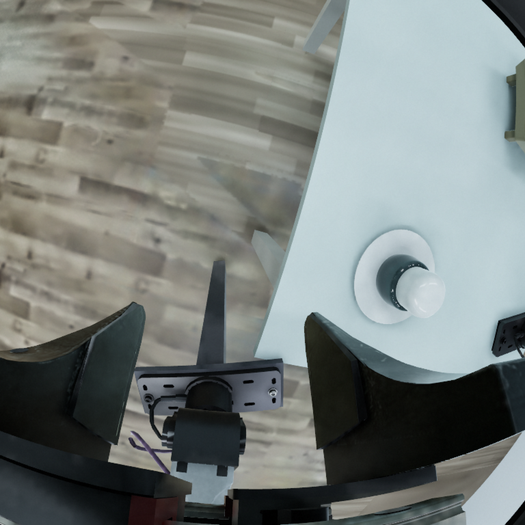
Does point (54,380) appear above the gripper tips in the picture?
no
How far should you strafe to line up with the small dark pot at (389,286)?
20.1 cm right
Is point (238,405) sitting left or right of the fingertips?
right
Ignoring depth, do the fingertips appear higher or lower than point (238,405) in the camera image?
higher
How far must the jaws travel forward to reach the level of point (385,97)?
31.5 cm
